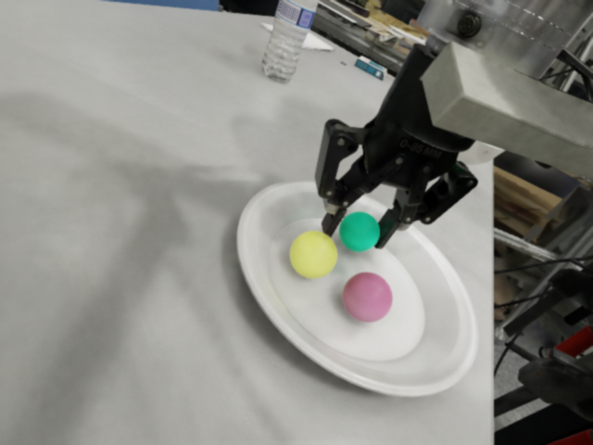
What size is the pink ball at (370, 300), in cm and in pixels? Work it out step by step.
True size: about 3.8 cm
Opposite edges: (349, 279), (385, 315)
Apparent size = sqrt((385 - 349)^2 + (315 - 279)^2) = 51 px
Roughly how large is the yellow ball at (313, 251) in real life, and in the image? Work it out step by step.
True size: about 3.9 cm
Opposite edges: (313, 231), (313, 279)
Apparent size = 279 - 231 = 48 px
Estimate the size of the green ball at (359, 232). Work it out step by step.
True size: about 3.9 cm
Opposite edges: (359, 211), (359, 251)
Apparent size = 251 - 211 = 40 px
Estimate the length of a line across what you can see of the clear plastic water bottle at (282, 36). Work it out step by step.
True size: about 5.7 cm
Opposite edges: (271, 33), (302, 42)
Apparent size = sqrt((302 - 271)^2 + (42 - 33)^2) = 32 px
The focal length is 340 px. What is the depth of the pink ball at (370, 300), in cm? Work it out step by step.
Depth = focal length * true size / apparent size = 340 * 3.8 / 51 = 25.3 cm
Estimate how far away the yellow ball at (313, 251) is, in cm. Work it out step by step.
Depth = focal length * true size / apparent size = 340 * 3.9 / 48 = 27.6 cm
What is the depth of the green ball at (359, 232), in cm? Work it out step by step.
Depth = focal length * true size / apparent size = 340 * 3.9 / 40 = 33.1 cm
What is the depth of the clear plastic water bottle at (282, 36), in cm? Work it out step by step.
Depth = focal length * true size / apparent size = 340 * 5.7 / 32 = 60.6 cm
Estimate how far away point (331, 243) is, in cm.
27.7
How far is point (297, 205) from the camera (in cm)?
34.4
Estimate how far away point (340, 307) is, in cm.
28.3
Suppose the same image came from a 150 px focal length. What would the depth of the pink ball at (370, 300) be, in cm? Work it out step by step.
Depth = focal length * true size / apparent size = 150 * 3.8 / 51 = 11.2 cm
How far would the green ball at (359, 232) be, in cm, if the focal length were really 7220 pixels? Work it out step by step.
Depth = focal length * true size / apparent size = 7220 * 3.9 / 40 = 704.0 cm
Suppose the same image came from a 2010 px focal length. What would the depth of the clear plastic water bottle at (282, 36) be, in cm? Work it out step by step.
Depth = focal length * true size / apparent size = 2010 * 5.7 / 32 = 358.0 cm
